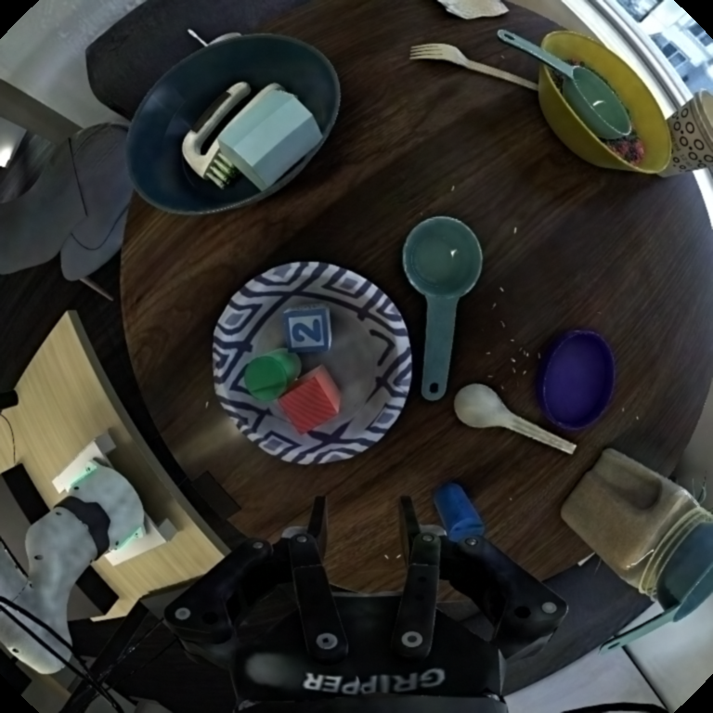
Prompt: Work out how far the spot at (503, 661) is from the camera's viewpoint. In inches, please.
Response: about 2.4 in

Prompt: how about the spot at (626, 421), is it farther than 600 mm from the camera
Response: no

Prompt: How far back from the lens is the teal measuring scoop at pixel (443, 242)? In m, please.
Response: about 0.250 m

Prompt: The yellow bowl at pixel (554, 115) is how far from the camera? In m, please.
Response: about 0.210 m

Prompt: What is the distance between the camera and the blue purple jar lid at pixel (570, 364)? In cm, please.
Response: about 26.6 cm

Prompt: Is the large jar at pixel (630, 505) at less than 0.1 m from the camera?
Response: no

